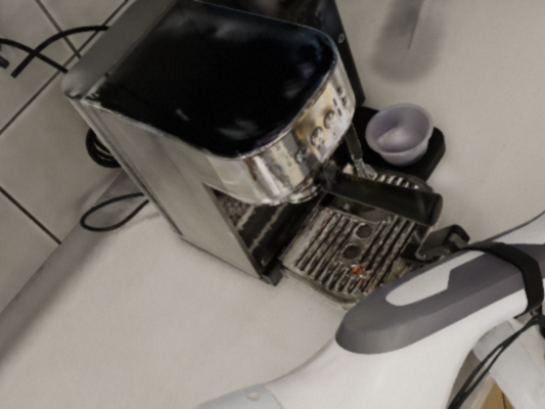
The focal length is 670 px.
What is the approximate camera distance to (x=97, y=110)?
2.250ft

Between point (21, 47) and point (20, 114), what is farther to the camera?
point (20, 114)

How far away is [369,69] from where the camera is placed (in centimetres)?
101.0

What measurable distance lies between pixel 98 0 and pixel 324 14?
1.052 feet

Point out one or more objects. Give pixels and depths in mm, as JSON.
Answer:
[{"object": "espresso machine", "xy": [225, 145], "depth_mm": 586}, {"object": "cup", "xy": [397, 134], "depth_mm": 888}]

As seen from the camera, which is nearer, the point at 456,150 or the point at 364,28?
the point at 456,150

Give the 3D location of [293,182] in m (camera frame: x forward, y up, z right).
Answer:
(0.618, 0.020, 0.020)

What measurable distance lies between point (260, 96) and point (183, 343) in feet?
1.234

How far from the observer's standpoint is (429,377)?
376mm

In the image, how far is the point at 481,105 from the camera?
0.901m

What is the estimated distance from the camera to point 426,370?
1.232ft

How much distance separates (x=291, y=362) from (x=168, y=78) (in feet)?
1.157

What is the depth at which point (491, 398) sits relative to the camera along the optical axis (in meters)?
0.928

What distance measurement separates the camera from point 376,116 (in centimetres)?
86.6

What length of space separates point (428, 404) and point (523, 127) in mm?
578

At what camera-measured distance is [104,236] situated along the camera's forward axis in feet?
3.255

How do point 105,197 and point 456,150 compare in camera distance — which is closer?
point 456,150

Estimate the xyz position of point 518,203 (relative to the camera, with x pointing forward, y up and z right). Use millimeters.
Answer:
(798, 1, 295)
